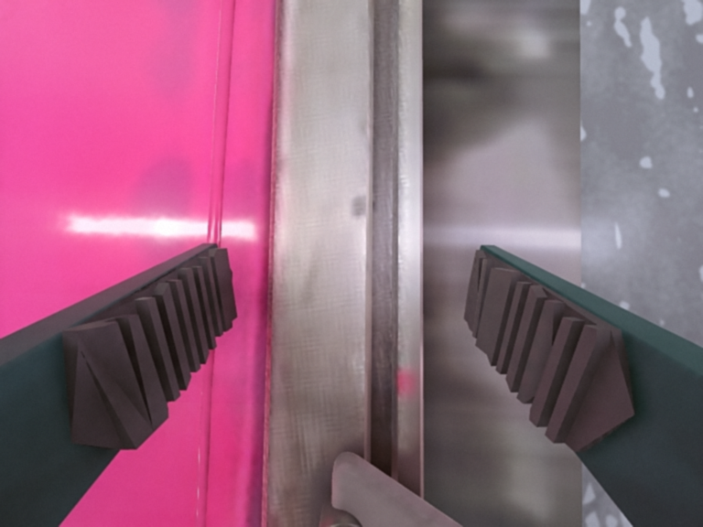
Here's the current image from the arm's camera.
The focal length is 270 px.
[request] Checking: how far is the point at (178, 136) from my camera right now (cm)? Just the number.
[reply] 10.3
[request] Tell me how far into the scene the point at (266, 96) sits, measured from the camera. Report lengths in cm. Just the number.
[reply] 10.3
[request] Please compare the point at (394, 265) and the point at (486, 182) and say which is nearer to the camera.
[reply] point at (394, 265)
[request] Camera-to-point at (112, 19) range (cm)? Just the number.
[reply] 10.7
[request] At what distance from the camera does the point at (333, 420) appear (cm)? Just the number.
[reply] 7.2
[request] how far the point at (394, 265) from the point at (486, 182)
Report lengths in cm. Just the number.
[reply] 5.8
